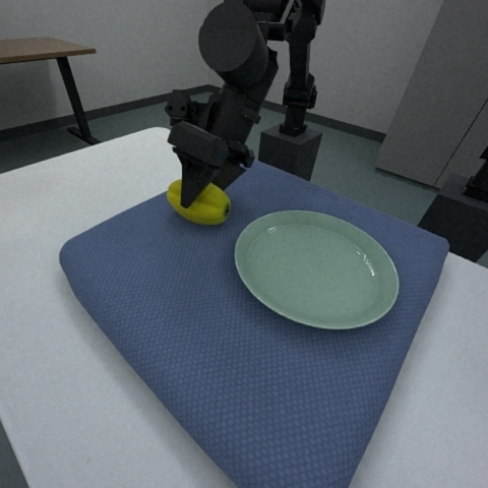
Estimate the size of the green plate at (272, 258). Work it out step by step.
Actual size ≈ 19.8 cm
Edge pixels: (235, 243), (397, 296)
Apparent size = √((397 − 235)² + (296 − 243)²) = 170 px
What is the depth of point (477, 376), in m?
0.312
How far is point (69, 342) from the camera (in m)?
0.327
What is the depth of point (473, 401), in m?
0.293
